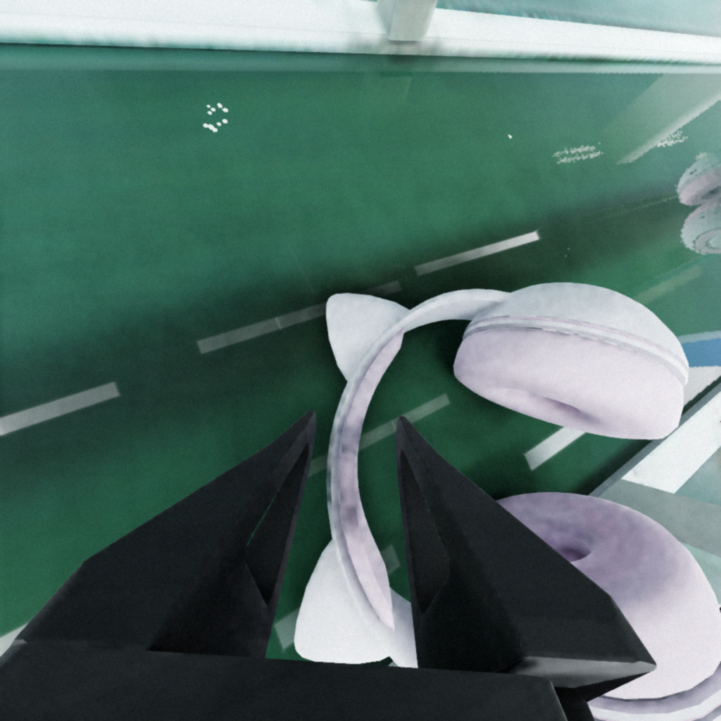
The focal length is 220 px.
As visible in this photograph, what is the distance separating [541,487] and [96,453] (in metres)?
0.278

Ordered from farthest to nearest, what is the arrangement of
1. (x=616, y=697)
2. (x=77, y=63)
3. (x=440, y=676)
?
(x=77, y=63)
(x=616, y=697)
(x=440, y=676)

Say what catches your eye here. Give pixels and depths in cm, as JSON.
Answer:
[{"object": "white pink cat ear headphones", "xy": [348, 611], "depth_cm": 9.3}]

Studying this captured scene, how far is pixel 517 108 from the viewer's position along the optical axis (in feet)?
0.727

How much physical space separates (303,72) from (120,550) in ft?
0.938

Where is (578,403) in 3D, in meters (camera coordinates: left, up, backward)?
(-0.094, -0.018, -0.093)

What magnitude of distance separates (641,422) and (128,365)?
0.240 meters

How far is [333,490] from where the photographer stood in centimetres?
9.7

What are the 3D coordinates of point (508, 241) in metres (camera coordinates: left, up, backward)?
(-0.131, 0.105, -0.192)

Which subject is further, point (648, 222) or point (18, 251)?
point (648, 222)

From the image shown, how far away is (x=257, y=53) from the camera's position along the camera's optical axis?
0.523ft

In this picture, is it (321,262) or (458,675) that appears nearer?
(458,675)

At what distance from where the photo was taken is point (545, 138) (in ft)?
0.738

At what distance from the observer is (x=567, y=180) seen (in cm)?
22.4

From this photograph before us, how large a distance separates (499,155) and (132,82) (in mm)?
285

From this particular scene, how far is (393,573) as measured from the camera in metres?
0.131

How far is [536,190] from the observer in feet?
0.690

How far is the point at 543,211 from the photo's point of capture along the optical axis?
208 mm
